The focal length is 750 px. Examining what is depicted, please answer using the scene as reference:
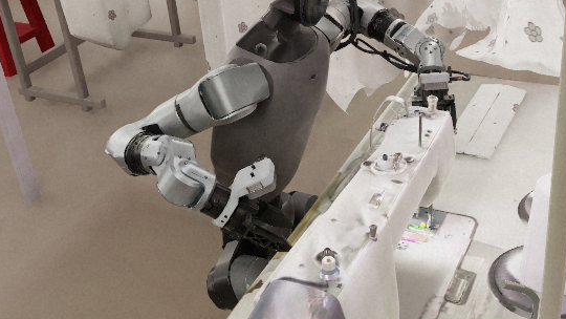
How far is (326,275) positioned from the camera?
2.672ft

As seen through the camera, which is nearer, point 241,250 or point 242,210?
point 242,210

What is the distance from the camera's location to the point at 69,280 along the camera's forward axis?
245.6 centimetres

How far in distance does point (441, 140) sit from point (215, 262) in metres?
1.505

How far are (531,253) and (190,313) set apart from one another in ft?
5.736

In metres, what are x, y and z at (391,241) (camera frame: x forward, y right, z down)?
(0.920, 0.134, 0.101)

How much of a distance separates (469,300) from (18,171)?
6.978 ft

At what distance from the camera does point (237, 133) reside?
122.9cm

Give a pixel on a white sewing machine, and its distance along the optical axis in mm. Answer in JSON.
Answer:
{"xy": [373, 279], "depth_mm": 872}

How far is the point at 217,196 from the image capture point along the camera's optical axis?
1042 mm

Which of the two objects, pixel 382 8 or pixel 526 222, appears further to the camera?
pixel 382 8

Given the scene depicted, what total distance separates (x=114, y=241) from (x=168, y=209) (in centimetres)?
23.8

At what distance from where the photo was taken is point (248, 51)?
1167 mm

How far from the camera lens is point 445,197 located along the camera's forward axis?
1311 millimetres

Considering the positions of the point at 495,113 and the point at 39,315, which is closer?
the point at 495,113

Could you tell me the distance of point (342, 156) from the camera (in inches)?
116.43

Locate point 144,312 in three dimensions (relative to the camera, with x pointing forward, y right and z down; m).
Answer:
(2.296, -0.423, 0.464)

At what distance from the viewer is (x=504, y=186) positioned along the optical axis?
132.5 cm
